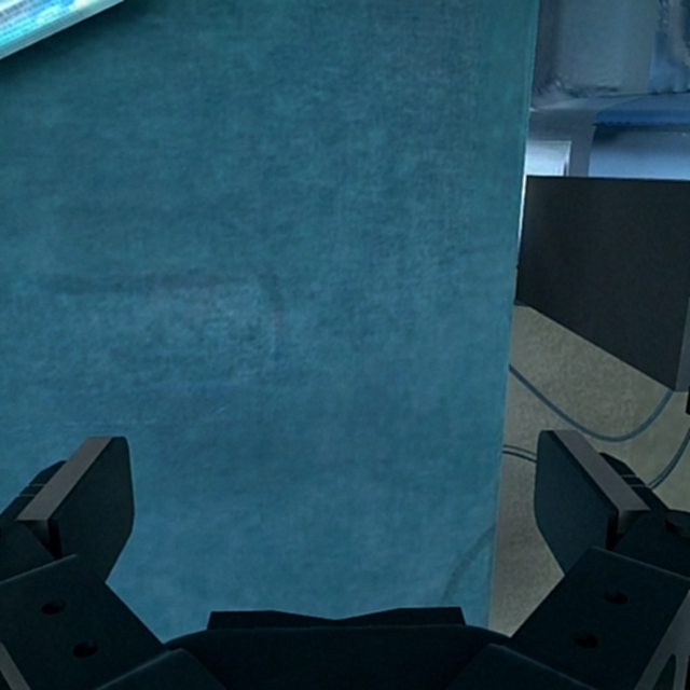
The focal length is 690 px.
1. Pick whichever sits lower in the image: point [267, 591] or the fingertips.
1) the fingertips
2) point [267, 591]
2
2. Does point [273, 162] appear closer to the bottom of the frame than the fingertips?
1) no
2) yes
1
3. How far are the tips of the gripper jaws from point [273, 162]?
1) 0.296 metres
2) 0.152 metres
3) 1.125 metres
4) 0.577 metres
1
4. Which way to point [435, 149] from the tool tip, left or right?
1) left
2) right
2
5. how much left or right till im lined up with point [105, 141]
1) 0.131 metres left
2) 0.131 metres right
1
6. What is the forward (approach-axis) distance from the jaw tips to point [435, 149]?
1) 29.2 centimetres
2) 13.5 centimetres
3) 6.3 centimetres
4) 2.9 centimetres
1
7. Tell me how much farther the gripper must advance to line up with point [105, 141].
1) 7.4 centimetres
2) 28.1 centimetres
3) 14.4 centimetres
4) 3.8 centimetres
2
